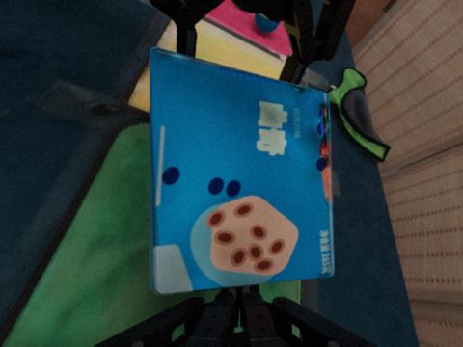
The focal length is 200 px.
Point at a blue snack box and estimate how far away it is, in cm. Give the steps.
Location: (237, 165)
Endpoints: (242, 70), (242, 287)
Apparent size = 287 - 70 = 217 px
Actual size ≈ 15.6 cm
Depth = focal length × actual size / apparent size = 200 × 15.6 / 217 = 14.4 cm
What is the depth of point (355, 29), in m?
1.070
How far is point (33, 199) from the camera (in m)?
0.201
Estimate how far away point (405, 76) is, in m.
0.723
